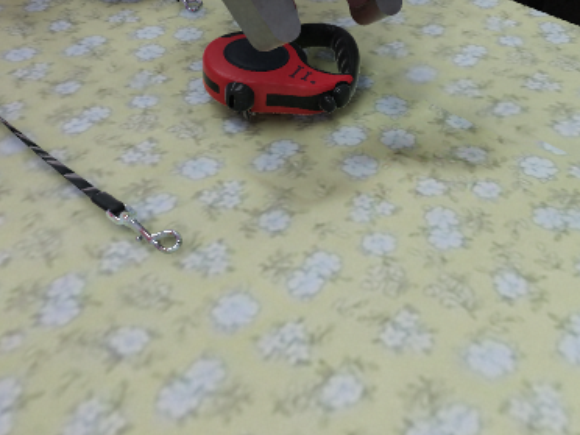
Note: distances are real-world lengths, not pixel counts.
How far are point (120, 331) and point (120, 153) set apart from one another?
0.160 meters

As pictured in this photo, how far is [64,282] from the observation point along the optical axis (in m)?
0.440

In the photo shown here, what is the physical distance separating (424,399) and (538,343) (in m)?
0.068

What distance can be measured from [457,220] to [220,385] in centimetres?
17.4

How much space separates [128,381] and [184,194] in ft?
0.471

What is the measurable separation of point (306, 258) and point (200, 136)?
0.477ft

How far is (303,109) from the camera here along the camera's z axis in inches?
21.38

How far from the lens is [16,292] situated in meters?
0.437

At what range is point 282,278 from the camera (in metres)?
0.431

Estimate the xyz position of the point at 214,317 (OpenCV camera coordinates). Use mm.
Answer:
(-39, 52, 413)

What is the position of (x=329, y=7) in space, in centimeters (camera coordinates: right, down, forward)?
(3.6, -18.7, 68.5)

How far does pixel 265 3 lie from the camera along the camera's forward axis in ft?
1.500

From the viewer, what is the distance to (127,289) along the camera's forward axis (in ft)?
1.422

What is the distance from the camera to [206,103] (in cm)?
57.3

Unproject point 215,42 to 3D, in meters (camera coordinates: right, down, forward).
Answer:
(-0.053, -0.126, 0.565)

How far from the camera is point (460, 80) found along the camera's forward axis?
22.79 inches

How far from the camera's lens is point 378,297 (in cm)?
41.5
